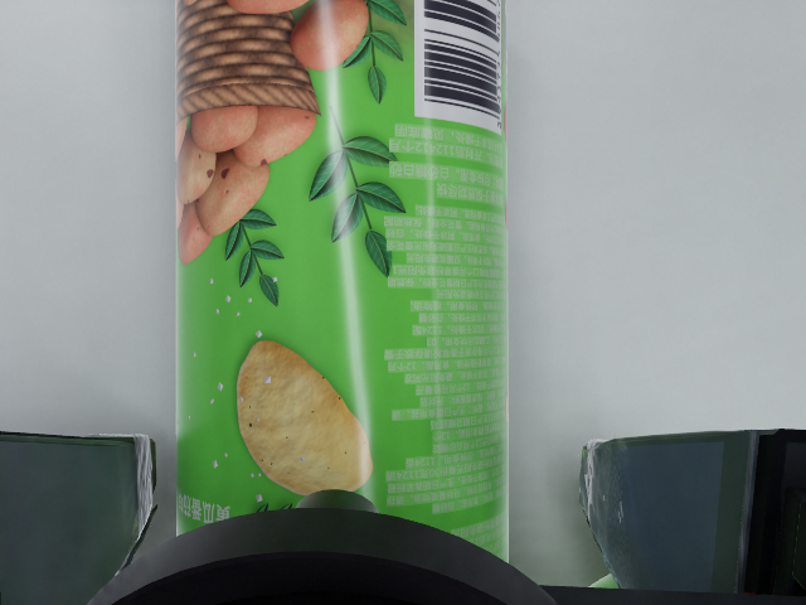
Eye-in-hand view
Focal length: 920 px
Prompt: Pixel (547, 267): does the gripper go up or down in its camera picture to point straight at it?
Response: up

Prompt: My camera shows pixel (145, 202); should I move up or down in this frame to point straight at it?
Response: up

Prompt: For alignment with pixel (547, 267), would you move the gripper left or right?
Response: right

Prompt: left/right + up/down from the gripper axis to pixel (163, 159)
Response: left by 50 mm / up by 63 mm

Prompt: how far do I still have to push forward to be even with pixel (547, 267)
Response: 41 mm

Prompt: how far is pixel (163, 159) in front of gripper along the direction its pointing
Response: 34 mm

Prompt: Sideways adjustment for pixel (145, 202)?
Response: left by 54 mm

